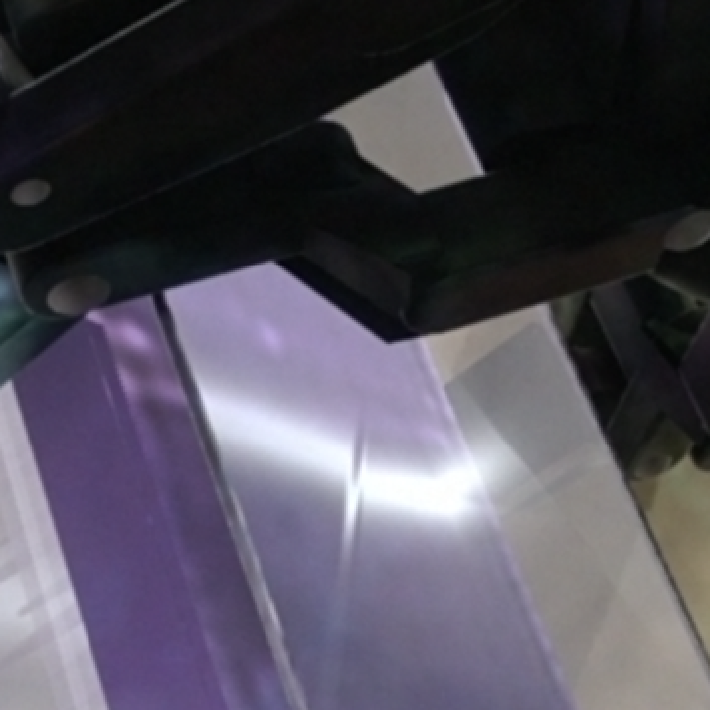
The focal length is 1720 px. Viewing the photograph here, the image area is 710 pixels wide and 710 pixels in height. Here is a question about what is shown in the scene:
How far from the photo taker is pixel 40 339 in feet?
0.55

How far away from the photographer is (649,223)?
15.6 centimetres

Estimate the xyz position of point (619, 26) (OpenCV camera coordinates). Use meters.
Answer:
(0.023, -0.028, 0.149)

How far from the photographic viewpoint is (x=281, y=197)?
15.2 cm

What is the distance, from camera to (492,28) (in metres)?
0.16

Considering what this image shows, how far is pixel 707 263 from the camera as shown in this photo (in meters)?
0.16

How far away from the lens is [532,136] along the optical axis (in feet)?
0.55

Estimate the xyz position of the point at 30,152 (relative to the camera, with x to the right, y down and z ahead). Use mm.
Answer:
(-25, -16, 137)

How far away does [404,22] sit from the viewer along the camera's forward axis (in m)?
0.14

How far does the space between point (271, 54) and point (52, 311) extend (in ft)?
0.11

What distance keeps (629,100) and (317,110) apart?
0.03 metres

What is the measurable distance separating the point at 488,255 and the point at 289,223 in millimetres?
18

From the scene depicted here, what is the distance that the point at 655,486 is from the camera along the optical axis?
1.121 feet

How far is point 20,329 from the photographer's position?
164mm

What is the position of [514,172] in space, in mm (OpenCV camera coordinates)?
(15, -17, 158)
